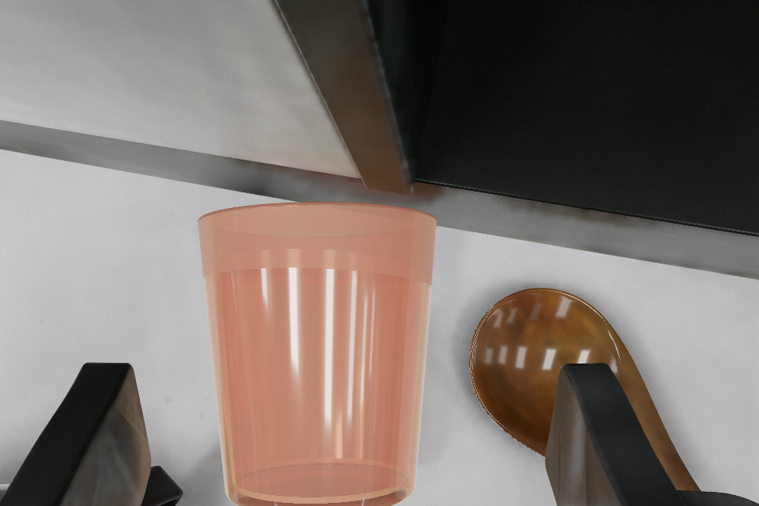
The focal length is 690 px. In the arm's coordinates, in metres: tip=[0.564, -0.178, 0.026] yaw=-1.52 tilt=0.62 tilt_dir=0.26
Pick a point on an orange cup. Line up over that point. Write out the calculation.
Orange cup: at (341, 373)
Spot straight below the gripper: (393, 386)
Offset right in the image ≈ -0.013 m
Offset up in the image ≈ 0.003 m
Image right, in the arm's axes = (cos(yaw), sin(yaw)) = (cos(-1.52), sin(-1.52)) = (0.051, -0.999)
Image up, in the arm's axes = (-sin(yaw), cos(yaw)) = (0.999, 0.051)
Move = offset right * image right + offset up * image up = -0.013 * (0.051, -0.999) + 0.003 * (0.999, 0.051) = (0.002, 0.013) m
Goal = tip + move = (0.564, -0.178) + (0.002, 0.013) = (0.566, -0.165) m
Distance to move = sqrt(0.002^2 + 0.013^2) = 0.013 m
Lined up already (within 0.02 m)? 0.013 < 0.02, so yes
